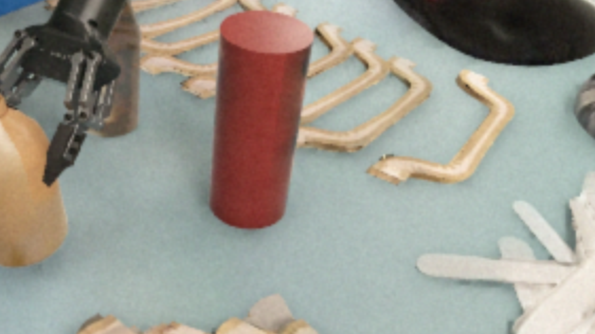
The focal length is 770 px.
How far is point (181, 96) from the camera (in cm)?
87.7
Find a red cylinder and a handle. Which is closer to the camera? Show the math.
Red cylinder: at (276, 62), depth ≈ 60.6 cm
Handle: at (373, 130), depth ≈ 83.6 cm
Compare the depths: 60.6 < 83.6
Closer: red cylinder
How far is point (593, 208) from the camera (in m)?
0.750
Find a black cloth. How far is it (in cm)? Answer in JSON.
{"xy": [532, 3], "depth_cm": 108.4}
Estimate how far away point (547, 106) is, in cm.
94.5
